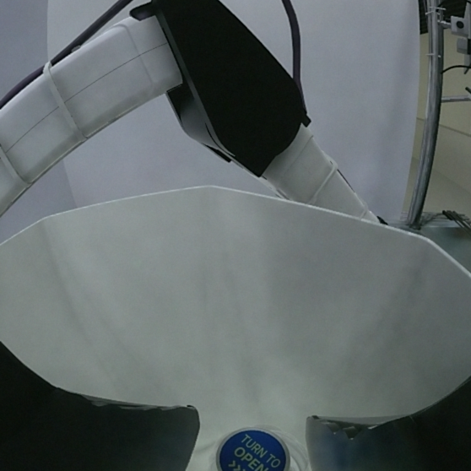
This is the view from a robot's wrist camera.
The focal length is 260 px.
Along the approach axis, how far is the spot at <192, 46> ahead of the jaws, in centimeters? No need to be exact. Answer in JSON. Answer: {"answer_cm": 3}
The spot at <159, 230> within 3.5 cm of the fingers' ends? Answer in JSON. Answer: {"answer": false}
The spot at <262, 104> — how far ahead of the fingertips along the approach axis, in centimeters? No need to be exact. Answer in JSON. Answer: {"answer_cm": 7}
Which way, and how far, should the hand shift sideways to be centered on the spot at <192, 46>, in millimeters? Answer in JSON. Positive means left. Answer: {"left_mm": 31}
